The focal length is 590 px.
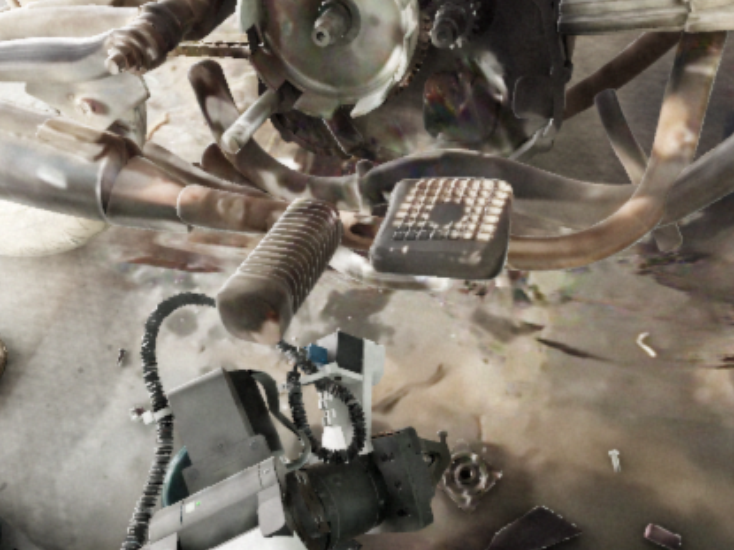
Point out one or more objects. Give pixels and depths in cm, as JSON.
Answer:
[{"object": "footrest rubber", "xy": [273, 306], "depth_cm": 29.8}]

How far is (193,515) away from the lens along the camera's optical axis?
268 millimetres

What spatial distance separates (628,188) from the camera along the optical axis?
1.308 ft

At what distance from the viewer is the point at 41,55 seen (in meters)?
0.395

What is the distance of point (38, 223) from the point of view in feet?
2.244

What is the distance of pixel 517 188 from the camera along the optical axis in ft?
1.360

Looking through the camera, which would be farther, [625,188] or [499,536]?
[499,536]

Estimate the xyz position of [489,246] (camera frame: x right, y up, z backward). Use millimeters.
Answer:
(53, 11, -258)

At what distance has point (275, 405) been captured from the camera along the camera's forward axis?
0.393 metres

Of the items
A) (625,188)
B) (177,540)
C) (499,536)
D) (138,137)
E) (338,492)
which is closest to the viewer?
(177,540)

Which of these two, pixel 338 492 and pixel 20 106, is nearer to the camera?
pixel 338 492

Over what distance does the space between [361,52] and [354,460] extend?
276 millimetres

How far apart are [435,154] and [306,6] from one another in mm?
129

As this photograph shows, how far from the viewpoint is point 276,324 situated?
0.999 feet

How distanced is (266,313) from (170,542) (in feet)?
0.379

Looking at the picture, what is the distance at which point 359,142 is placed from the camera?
457 millimetres

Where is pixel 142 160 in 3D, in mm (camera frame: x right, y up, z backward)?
(-166, 83, -441)

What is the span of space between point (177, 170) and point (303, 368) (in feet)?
0.583
